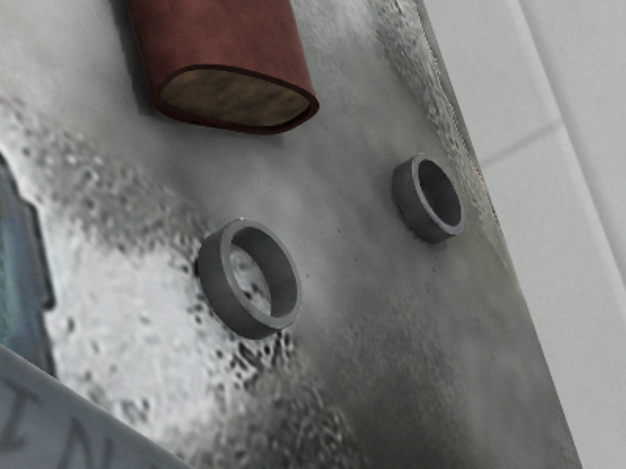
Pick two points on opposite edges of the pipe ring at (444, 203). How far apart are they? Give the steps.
Actual span ~ 2.2 cm
Edge pixels: (407, 159), (447, 238)
Apparent span = sqrt((447 - 407)**2 + (238 - 159)**2) = 89 px
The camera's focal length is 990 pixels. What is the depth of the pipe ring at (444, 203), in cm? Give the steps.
Distance from the camera = focal length * actual span / apparent span = 990 * 2.2 / 89 = 24.5 cm
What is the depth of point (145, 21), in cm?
18.0
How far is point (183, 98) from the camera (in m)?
0.187
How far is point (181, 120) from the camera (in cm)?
19.2
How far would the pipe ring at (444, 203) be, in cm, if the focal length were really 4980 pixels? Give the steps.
Distance from the camera = focal length * actual span / apparent span = 4980 * 2.2 / 89 = 123.1 cm
